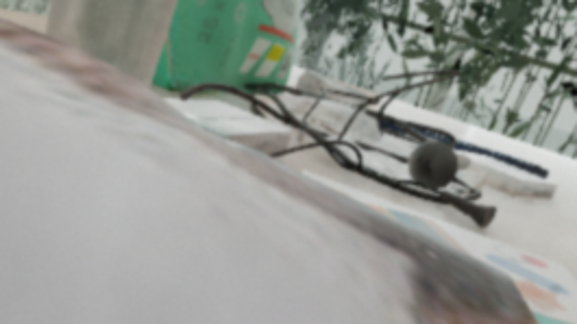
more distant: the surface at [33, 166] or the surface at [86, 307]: The surface at [33, 166]
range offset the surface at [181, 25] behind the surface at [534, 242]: 93 millimetres
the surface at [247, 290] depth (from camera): 113 millimetres
